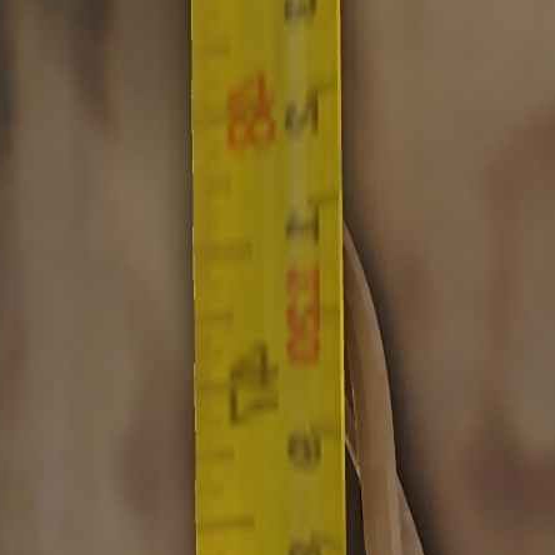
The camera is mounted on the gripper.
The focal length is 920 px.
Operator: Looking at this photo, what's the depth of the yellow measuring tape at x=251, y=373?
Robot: 0.086 metres
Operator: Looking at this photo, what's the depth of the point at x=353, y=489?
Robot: 0.103 metres
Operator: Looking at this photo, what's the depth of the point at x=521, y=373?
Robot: 0.097 metres
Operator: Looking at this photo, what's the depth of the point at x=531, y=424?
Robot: 0.097 metres
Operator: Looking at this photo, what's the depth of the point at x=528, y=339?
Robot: 0.096 metres
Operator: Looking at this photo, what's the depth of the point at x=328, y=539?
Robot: 0.081 metres
